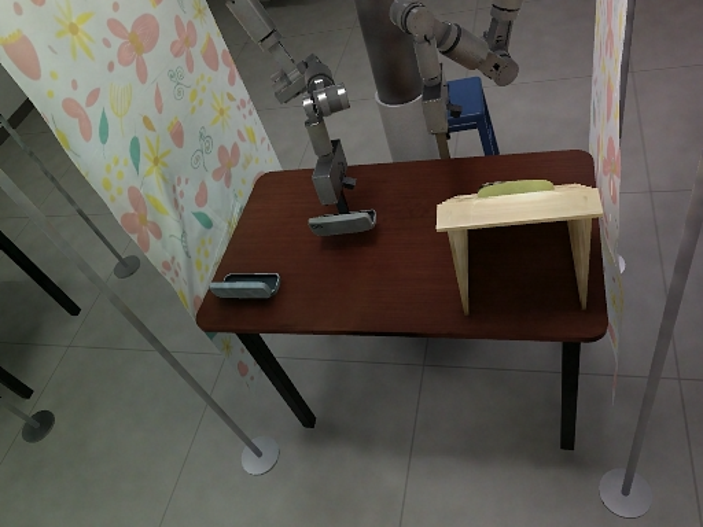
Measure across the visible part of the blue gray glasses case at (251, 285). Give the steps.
Actual size ≈ 17.6 cm
Edges: (210, 285), (279, 285)
Size in pixels = 279 − 210 = 69 px
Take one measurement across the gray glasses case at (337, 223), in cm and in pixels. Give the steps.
Actual size ≈ 17.8 cm
Edges: (308, 227), (376, 219)
Size in pixels = √((376 − 308)² + (227 − 219)²) = 68 px
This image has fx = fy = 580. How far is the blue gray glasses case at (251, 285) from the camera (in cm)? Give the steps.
Depth = focal length × actual size / size in pixels = 580 × 17.6 / 69 = 147.9 cm
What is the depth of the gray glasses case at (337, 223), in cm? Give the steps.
Depth = focal length × actual size / size in pixels = 580 × 17.8 / 68 = 151.8 cm
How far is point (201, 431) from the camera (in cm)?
217.5
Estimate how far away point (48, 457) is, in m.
2.279
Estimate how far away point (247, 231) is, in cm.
170.2
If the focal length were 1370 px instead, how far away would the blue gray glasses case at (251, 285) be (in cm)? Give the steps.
Depth = focal length × actual size / size in pixels = 1370 × 17.6 / 69 = 349.4 cm
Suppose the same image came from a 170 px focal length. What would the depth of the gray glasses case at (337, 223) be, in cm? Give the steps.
Depth = focal length × actual size / size in pixels = 170 × 17.8 / 68 = 44.5 cm
